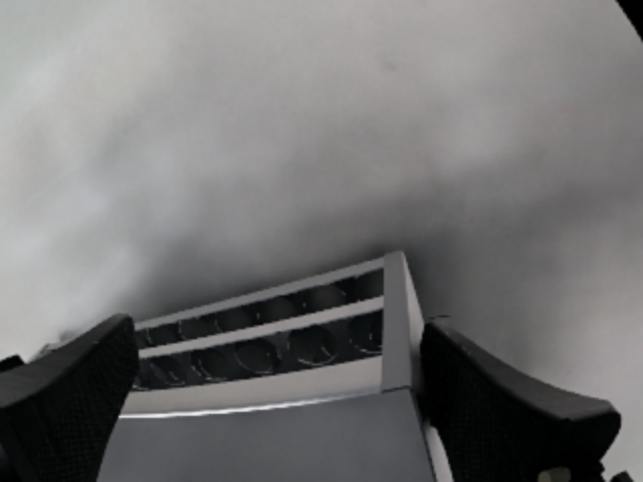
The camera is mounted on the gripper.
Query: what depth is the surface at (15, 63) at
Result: 6.9 in.
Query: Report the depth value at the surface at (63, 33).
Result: 6.5 in.
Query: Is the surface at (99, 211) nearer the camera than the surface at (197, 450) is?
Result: No.
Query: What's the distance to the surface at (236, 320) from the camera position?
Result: 8.2 in.
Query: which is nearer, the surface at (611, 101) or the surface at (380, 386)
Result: The surface at (380, 386).
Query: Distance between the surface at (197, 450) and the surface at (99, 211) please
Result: 5.9 in.
